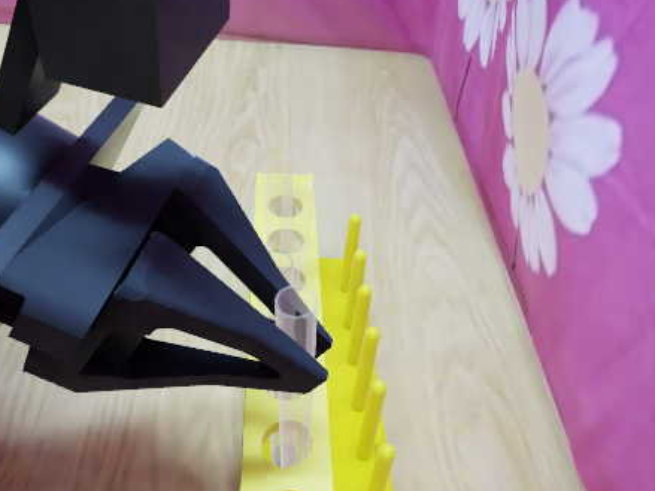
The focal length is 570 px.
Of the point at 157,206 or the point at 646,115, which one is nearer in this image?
the point at 157,206

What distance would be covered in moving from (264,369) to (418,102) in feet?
1.708

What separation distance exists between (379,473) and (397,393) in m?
0.107

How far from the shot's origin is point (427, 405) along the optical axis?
367 millimetres

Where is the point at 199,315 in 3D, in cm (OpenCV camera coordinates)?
(-3.4, 1.9, 15.6)

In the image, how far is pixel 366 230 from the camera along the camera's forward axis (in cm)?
48.7

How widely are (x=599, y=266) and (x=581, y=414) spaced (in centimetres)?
8.7

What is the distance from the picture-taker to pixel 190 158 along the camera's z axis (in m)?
0.180

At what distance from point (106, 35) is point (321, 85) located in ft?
1.901

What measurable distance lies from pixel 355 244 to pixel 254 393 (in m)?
0.151

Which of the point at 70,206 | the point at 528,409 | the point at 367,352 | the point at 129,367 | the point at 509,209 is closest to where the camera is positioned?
the point at 70,206

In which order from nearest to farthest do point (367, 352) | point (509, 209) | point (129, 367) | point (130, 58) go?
point (130, 58) → point (129, 367) → point (367, 352) → point (509, 209)

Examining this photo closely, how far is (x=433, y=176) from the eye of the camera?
1.806 ft

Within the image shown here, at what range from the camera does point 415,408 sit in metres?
0.365

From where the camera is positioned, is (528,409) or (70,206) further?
(528,409)

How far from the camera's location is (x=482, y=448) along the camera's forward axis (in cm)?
34.6

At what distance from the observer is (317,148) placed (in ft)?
1.873

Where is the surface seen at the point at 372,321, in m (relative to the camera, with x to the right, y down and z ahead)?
(0.034, 0.056, 0.416)

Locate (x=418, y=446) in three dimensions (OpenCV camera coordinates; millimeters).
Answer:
(57, 125, 346)

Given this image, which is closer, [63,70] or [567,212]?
[63,70]

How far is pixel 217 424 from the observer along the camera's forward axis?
0.352m

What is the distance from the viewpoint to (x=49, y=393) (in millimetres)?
363

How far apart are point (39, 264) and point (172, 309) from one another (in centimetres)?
3.2
